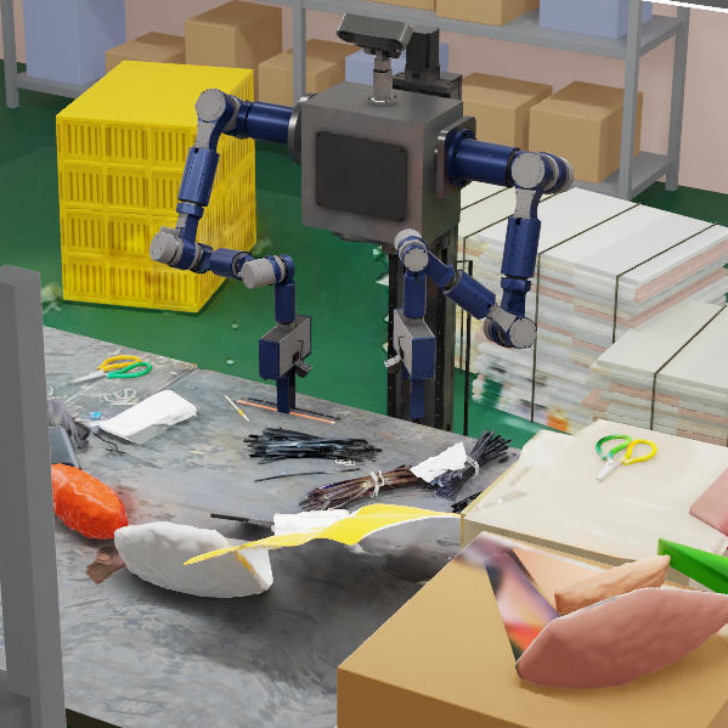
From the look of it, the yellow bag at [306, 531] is 3.67 meters from the camera.
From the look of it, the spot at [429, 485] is 4.19 meters from the camera.
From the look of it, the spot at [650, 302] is 5.74 meters from the camera.
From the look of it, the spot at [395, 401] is 4.92 meters from the camera.
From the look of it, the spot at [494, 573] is 3.52 meters from the camera.
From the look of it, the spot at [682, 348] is 5.60 meters from the camera.
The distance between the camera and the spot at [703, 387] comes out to 5.42 meters.
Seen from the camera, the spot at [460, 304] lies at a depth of 4.17 meters.
